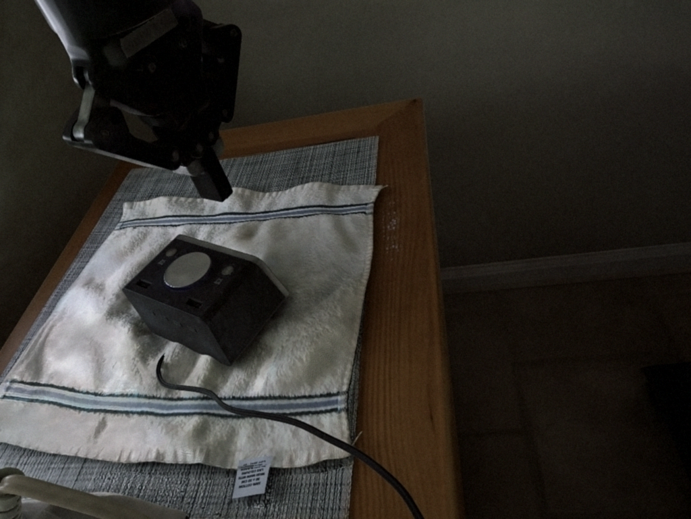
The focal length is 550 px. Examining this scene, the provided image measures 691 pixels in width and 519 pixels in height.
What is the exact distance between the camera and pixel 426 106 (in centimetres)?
101.3

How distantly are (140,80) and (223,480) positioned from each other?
0.862 feet

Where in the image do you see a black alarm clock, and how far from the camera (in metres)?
(195, 293), 0.420 metres

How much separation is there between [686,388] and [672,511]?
193 mm

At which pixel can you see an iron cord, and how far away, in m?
(110, 511), 0.217 m

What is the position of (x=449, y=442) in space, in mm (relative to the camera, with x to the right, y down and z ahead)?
(69, 121, 367)

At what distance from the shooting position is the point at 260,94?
1.021 metres

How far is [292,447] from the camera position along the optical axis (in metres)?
0.383

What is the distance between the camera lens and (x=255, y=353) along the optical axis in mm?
450

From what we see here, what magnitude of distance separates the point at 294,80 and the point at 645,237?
81.0 centimetres

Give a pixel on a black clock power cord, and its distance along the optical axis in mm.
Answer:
[340,444], 277 mm

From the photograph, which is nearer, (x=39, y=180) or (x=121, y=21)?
(x=121, y=21)

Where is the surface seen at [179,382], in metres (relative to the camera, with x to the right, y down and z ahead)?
(-0.134, 0.099, 0.446)

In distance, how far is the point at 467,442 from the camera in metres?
1.019

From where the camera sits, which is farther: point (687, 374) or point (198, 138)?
point (687, 374)

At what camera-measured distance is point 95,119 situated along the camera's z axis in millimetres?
279

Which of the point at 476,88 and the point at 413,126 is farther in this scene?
the point at 476,88

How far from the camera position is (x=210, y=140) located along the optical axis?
1.118 ft

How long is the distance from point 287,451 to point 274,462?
0.012 m

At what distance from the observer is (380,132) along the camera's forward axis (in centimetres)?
66.7
